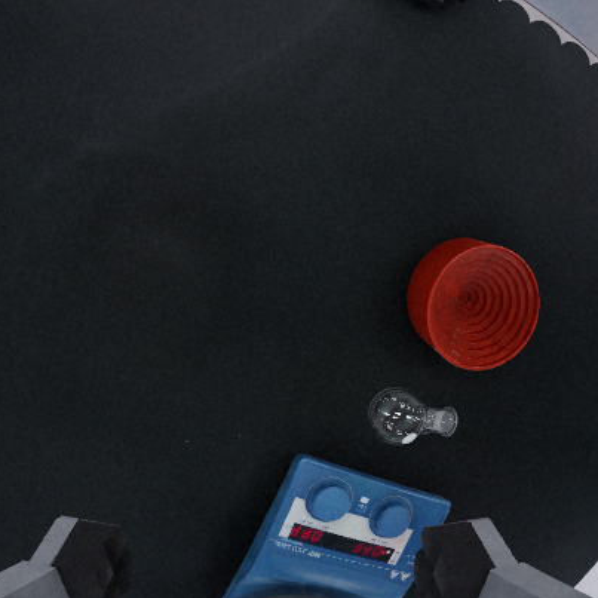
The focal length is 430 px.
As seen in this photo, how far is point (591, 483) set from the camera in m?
0.400

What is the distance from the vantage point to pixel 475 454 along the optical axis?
380mm

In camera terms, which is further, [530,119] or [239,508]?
[239,508]

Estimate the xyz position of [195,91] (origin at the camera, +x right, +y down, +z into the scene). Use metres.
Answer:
(-0.079, -0.162, 0.303)

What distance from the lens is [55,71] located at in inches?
11.46

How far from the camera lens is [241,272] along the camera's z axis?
1.098 ft

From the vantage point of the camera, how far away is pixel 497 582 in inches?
2.43

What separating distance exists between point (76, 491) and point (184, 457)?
0.452ft

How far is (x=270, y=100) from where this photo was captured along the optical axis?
0.307 m

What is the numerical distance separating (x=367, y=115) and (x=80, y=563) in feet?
1.075

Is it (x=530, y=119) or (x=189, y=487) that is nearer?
(x=530, y=119)

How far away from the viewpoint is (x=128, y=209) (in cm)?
32.0

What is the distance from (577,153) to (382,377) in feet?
0.893

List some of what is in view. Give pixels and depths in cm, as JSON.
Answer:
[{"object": "red flask stand", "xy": [456, 303], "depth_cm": 33.1}, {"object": "round bottom flask", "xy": [386, 408], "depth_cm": 32.0}, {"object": "blue hotplate stirrer", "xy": [330, 539], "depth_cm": 33.8}]

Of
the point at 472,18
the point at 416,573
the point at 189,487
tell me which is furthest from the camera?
the point at 189,487

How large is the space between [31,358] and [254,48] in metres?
0.333

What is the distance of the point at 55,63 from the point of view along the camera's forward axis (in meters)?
0.289

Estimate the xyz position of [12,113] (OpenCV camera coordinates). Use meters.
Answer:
(-0.248, -0.165, 0.296)
